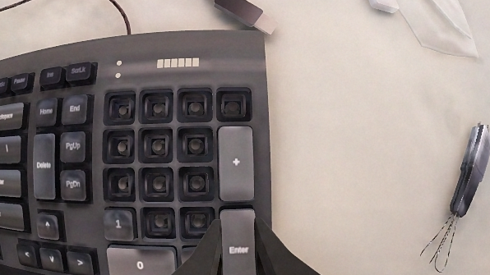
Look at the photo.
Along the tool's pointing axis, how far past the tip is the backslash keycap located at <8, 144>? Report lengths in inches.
0.7
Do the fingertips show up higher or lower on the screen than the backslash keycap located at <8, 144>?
lower
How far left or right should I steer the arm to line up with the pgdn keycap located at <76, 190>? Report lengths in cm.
left 7.9
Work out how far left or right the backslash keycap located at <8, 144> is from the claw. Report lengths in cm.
left 13.0
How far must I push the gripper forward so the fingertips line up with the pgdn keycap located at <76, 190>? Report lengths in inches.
0.3
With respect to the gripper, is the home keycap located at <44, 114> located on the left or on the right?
left
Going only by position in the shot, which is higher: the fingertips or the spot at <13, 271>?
the fingertips
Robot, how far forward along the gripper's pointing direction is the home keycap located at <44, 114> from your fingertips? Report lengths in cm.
2.8
